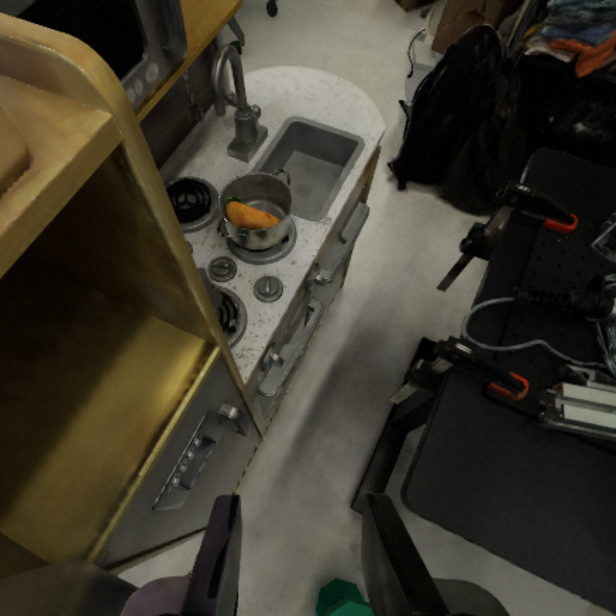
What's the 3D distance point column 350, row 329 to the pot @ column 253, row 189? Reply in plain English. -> The direct distance between point column 350, row 329 and the pot @ column 253, row 189 works out to 67.8cm.
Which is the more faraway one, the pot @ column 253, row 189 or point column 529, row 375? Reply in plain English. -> Depth comparison of the pot @ column 253, row 189 and point column 529, row 375: the farther is the pot @ column 253, row 189.
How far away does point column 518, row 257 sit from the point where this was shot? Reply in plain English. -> From where the picture was taken, point column 518, row 257 is about 52.9cm away.
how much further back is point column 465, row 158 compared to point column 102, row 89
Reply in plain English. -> Point column 465, row 158 sits deeper in the scene than point column 102, row 89, by 123.2cm.
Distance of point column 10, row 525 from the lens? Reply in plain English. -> Seen from the camera, point column 10, row 525 lies at a depth of 27.7cm.
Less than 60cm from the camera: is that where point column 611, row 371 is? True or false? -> true
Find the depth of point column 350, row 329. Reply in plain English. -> The distance from the camera to point column 350, row 329 is 124.8cm.
